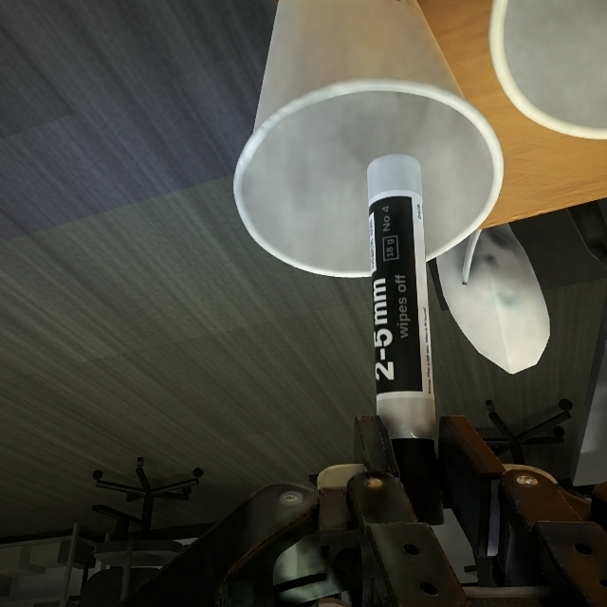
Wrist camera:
Prompt: So how far is the spot at <200, 90> from the spot at <285, 294> in m? Leave out the unit.
Response: 0.822

Prompt: Tell me which of the spot at <368, 432> and the spot at <555, 277> sits nearer to the lens.
Response: spot at <368, 432>

Prompt: I want to know how far the spot at <107, 268> is from the camera. (Unit: m) Leave out the unit.
Response: 1.800

